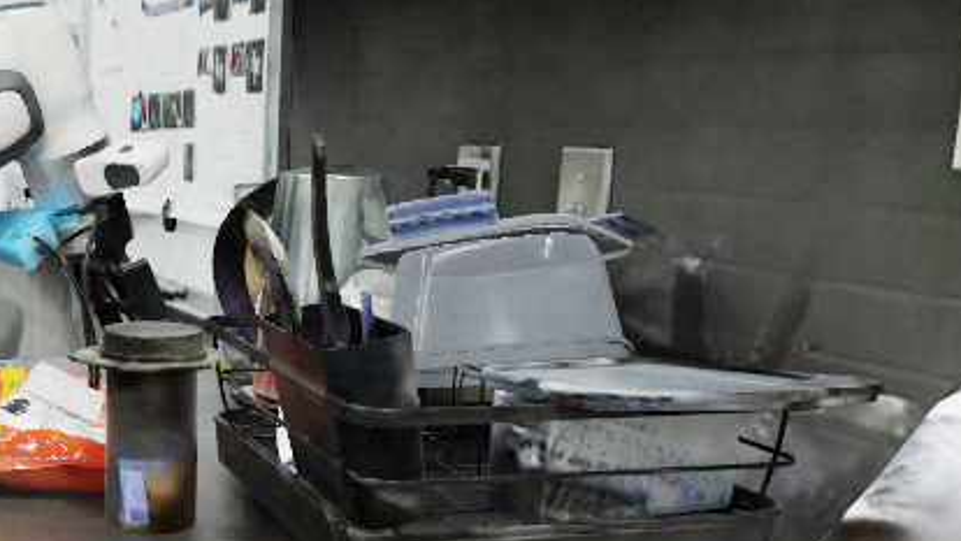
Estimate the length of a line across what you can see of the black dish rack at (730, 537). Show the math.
Physical span ≈ 40.7 cm
Edge pixels: (216, 444), (772, 534)
Span in pixels = sqrt((772 - 216)^2 + (534 - 444)^2) = 563 px
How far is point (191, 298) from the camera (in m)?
2.362
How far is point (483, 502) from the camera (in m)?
0.926
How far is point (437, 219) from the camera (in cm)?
86.5
